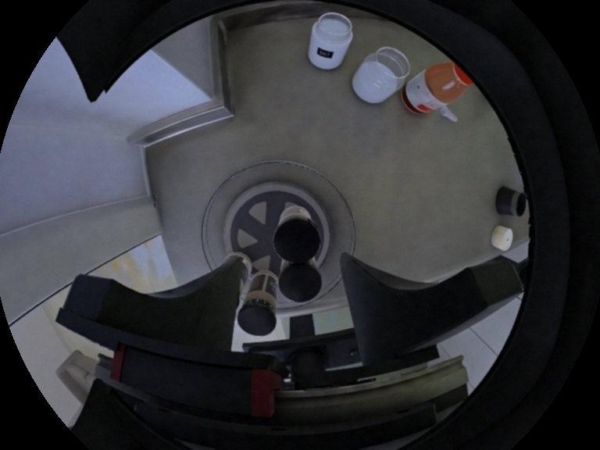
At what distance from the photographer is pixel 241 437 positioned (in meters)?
0.018

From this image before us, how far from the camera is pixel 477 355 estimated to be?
0.752 metres

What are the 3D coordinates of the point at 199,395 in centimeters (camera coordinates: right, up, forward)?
(-1.5, -2.6, 2.3)

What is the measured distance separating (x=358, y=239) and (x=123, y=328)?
30.6cm

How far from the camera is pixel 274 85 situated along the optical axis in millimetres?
256

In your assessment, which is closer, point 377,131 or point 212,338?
point 212,338

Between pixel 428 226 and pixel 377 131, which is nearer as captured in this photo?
pixel 377 131

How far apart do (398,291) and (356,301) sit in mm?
51

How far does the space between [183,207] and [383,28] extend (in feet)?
1.463

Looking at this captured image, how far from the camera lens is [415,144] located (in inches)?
11.03

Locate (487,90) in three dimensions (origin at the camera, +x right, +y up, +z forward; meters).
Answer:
(0.013, 0.009, 0.009)

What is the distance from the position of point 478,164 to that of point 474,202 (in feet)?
0.242

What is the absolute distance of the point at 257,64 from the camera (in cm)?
24.6

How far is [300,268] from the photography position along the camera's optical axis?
0.195m

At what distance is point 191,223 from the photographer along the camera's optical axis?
0.296 meters

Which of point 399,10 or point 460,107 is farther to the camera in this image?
point 460,107

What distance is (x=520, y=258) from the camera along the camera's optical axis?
1.741 ft
